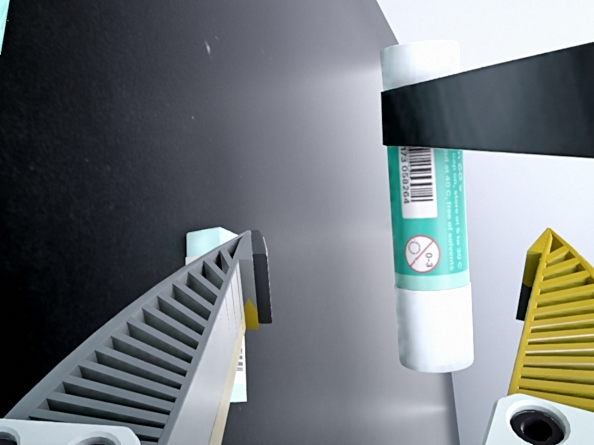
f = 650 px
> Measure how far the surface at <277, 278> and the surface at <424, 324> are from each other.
Roughly 0.144 m.
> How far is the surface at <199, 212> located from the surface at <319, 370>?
Somewhere around 0.127 m.
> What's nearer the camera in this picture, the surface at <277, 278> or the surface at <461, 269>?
The surface at <461, 269>, it seems.
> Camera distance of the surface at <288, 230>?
0.320 m.
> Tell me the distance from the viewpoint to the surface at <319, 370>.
0.328 m or so.
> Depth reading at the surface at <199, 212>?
0.242 m.
